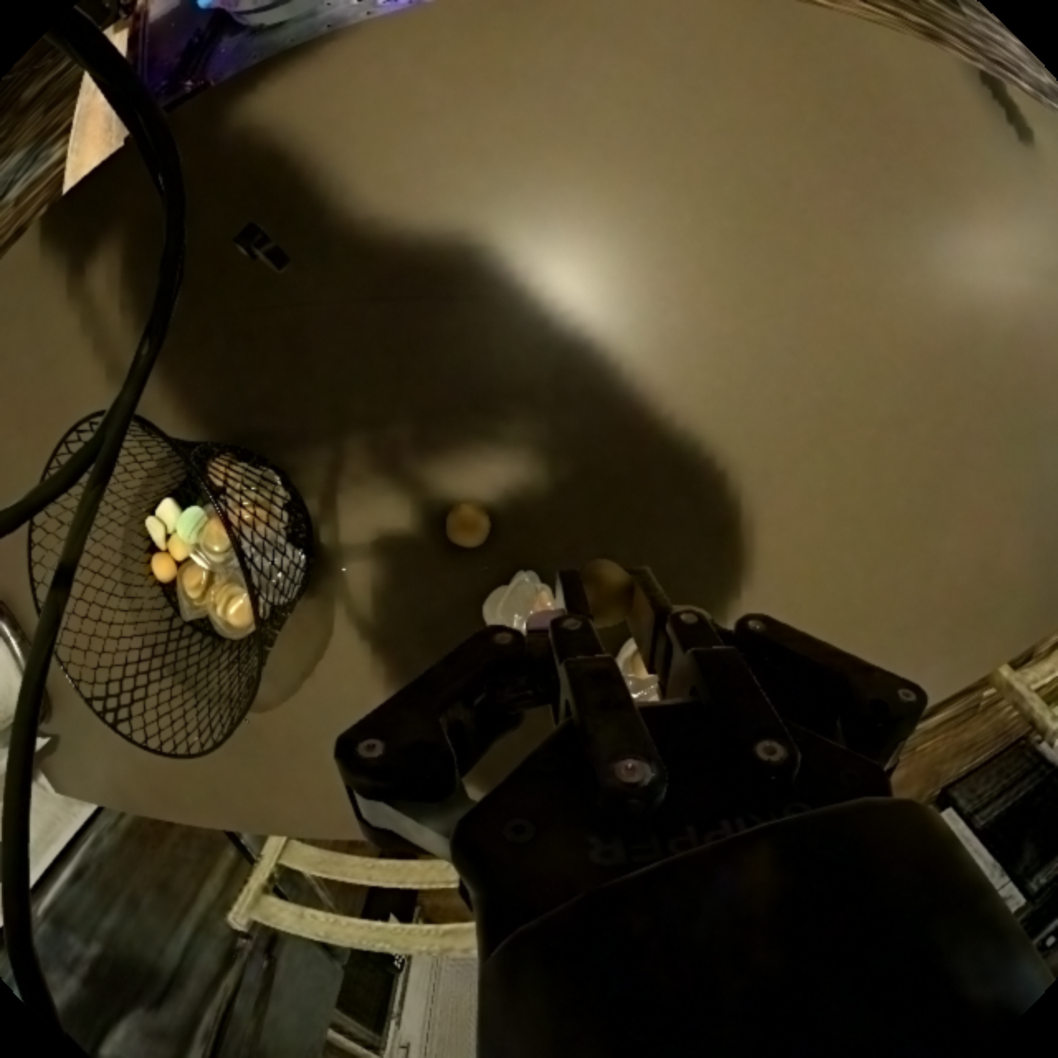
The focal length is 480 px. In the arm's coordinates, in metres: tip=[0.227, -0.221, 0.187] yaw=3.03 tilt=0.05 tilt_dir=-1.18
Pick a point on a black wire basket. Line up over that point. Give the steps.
Black wire basket: at (192, 480)
Where the gripper would land: (573, 520)
Error right in the image ≈ -0.249 m
Error up in the image ≈ 0.032 m
Image right, in the arm's axes = (cos(yaw), sin(yaw)) = (cos(3.03), sin(3.03)) = (-0.994, 0.111)
Image up, in the arm's axes = (-sin(yaw), cos(yaw)) = (-0.111, -0.994)
Move = error right * image right + error up * image up = -0.249 * (-0.994, 0.111) + 0.032 * (-0.111, -0.994) = (0.244, -0.059) m
Target = tip + move = (0.227, -0.221) + (0.244, -0.059) = (0.471, -0.280) m
Length of the move = sqrt(0.244^2 + (-0.059)^2) = 0.251 m
Lined up before the move (within 0.02 m)? 0.251 >= 0.02, so no
